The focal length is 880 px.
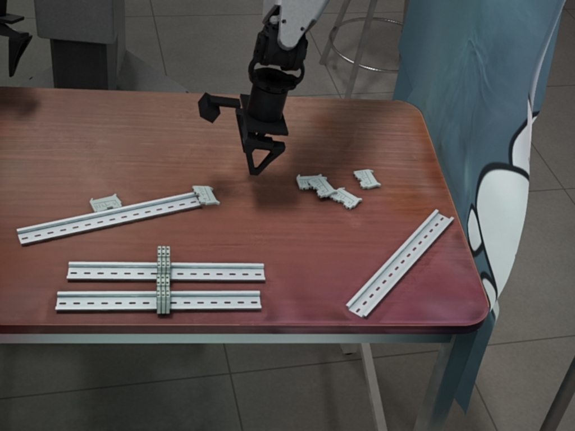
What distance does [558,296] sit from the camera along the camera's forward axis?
2.46 meters

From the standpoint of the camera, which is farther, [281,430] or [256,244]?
[281,430]

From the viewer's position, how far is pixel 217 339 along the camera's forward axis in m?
1.31

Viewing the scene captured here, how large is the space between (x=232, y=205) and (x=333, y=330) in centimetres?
30.3

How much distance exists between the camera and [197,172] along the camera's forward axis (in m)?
1.53

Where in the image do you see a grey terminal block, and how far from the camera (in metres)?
(371,180), 1.552 metres

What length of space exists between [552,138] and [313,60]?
3.015ft

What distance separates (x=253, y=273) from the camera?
1.35m

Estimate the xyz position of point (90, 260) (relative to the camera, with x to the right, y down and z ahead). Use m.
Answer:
(-0.302, 0.068, 1.343)

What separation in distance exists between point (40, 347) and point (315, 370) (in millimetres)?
678

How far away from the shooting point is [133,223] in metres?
1.42

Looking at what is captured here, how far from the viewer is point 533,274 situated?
2.52 m

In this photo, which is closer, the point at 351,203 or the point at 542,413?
the point at 351,203

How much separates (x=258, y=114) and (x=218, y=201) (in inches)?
7.23

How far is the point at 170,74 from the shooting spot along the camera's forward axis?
3140mm

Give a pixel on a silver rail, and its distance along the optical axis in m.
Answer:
(97, 299), 1.281 m

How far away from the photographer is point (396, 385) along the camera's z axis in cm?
216.4

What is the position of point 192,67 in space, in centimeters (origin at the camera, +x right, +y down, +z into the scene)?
(-34.6, -54.0, 319.5)

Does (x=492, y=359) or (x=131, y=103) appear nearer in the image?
(x=131, y=103)
